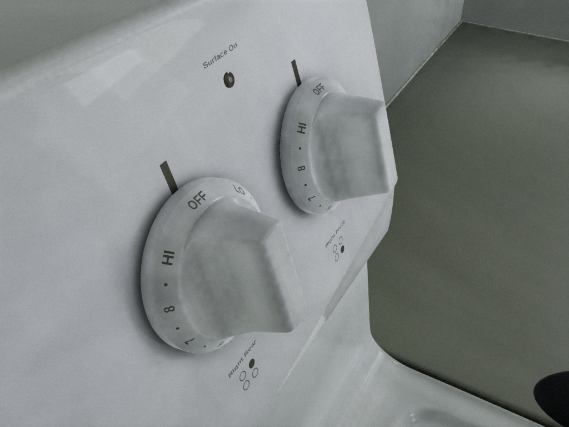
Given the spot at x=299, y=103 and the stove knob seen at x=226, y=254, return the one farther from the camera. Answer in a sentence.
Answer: The spot at x=299, y=103 is further.
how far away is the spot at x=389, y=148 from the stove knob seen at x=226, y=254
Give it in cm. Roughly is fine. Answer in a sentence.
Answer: It's about 8 cm.
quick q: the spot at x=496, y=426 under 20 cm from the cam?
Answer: no
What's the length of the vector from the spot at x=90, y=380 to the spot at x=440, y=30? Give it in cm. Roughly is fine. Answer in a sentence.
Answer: I'd say 74 cm.
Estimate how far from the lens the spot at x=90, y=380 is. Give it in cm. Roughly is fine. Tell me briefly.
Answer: About 14 cm from the camera.
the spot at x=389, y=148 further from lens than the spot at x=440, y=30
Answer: no
